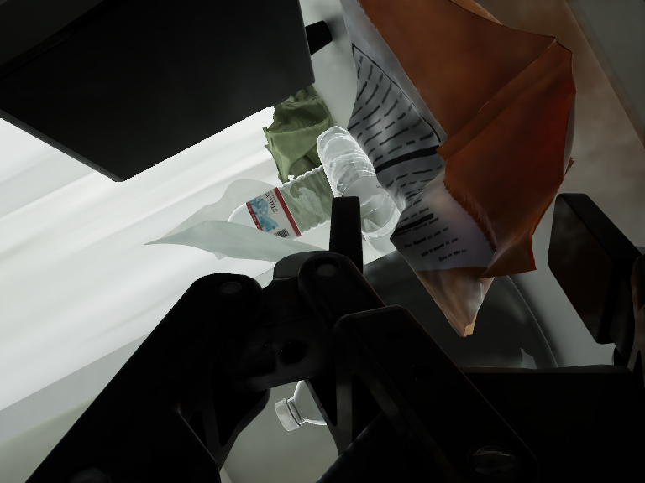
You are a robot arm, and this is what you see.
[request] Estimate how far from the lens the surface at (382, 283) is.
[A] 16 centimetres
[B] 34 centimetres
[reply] [B]
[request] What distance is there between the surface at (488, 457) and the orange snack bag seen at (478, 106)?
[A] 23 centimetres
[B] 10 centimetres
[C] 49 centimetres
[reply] [B]
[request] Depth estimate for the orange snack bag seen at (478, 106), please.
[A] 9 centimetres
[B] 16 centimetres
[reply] [B]
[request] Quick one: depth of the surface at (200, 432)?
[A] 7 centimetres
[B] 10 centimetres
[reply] [B]
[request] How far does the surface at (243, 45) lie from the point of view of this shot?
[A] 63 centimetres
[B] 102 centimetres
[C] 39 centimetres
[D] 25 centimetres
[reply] [C]
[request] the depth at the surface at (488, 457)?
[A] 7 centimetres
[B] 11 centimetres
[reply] [A]
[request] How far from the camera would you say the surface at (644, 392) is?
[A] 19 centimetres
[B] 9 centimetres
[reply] [B]
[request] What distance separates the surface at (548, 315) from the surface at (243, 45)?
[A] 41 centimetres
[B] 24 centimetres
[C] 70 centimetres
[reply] [B]
